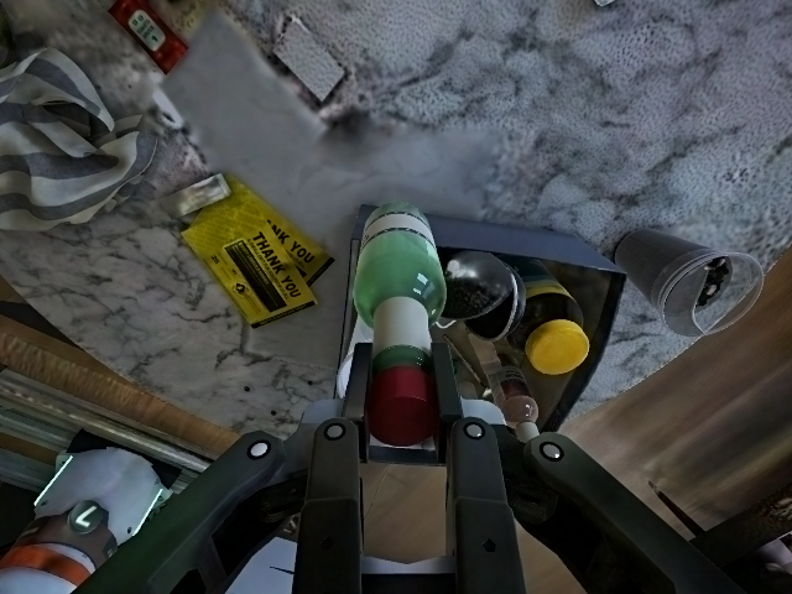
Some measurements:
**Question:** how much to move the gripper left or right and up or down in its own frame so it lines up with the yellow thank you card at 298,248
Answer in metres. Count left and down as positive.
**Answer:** [0.123, 0.079]

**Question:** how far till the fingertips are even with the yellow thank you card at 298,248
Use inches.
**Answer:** 12.5

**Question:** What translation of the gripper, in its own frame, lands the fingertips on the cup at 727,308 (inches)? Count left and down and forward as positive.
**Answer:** [-13.6, 4.3, 8.7]

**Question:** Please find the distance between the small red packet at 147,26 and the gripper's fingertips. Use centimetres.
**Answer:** 41.1

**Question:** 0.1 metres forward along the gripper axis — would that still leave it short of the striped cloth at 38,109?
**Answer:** yes

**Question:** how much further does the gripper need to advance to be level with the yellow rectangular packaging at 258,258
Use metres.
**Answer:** 0.316

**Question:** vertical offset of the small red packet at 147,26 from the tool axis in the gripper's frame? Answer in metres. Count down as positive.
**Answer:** -0.143

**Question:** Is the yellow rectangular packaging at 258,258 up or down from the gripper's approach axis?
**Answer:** down

